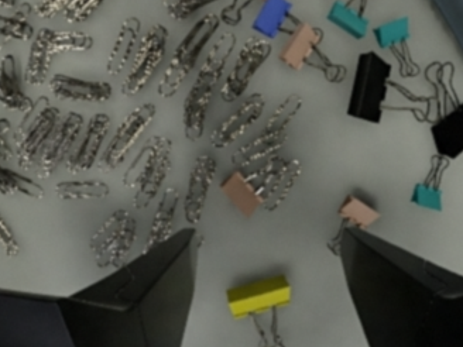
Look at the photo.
How far in front of the end effector tip, along its axis, is the black binder clip at <459, 138>?
Approx. 0.070m.
Is the yellow binder clip at <247, 302> positioned less than 0.058m from the arm's fingertips?
No.
Compute the lateral displacement of the peach binder clip at <240, 192> from the center of the fingertips.
Left by 0.010m.
From fingertips to the blue binder clip at <266, 16>, what's the distance?
Approx. 0.103m.
Suppose you drive the end effector forward by 0.04m. Would you still come up short of the peach binder clip at <240, 192>?
Yes.
How far laterally do the gripper fingers have to travel to be aligned with the black binder clip at <459, 138>?
Right by 0.118m.
